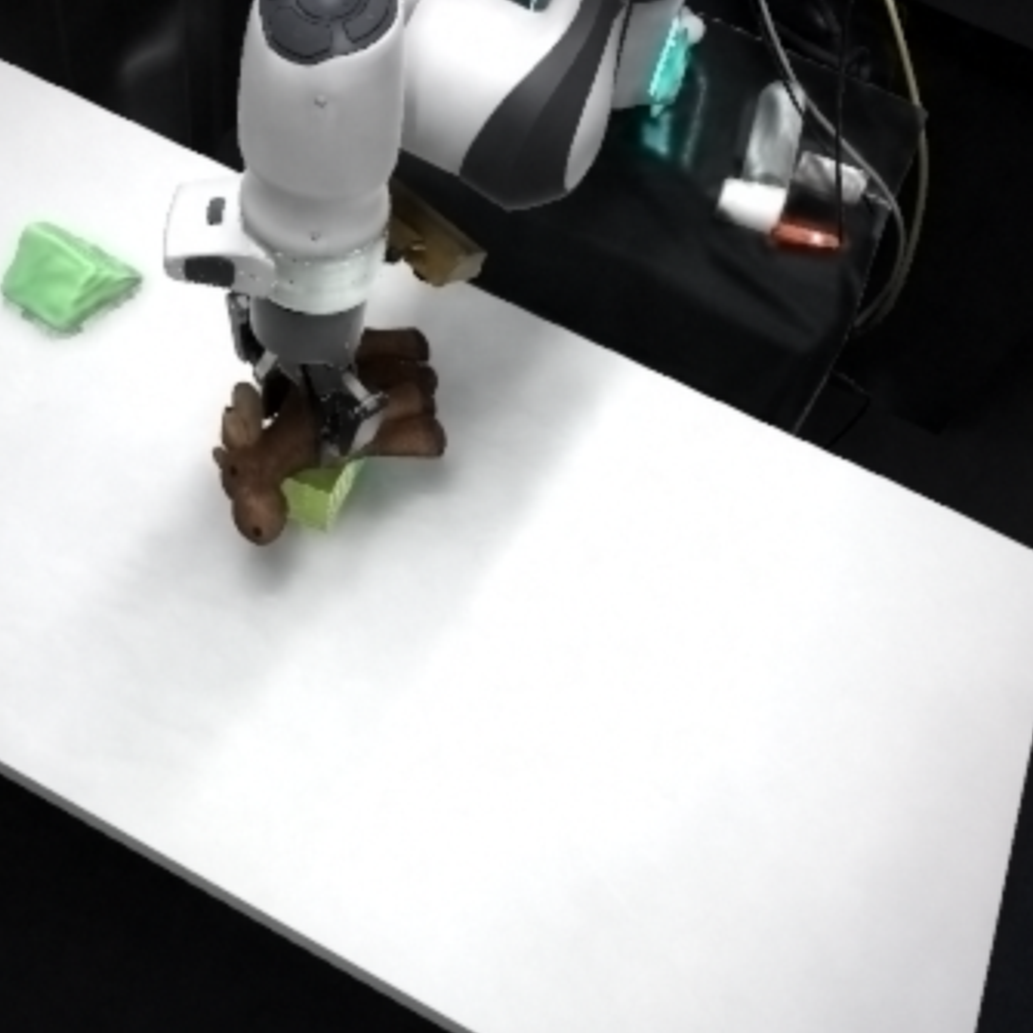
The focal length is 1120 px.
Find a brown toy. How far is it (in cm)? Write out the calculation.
Pixel: (275, 454)
Edges: (219, 467), (314, 458)
Size in pixels = √((314 − 219)² + (467 − 458)²) = 95 px
Actual size ≈ 7.1 cm
Depth = focal length × actual size ÷ size in pixels = 1120 × 7.1 ÷ 95 = 83.7 cm
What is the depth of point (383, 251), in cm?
66.8
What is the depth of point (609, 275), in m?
1.068
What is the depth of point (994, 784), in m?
0.873
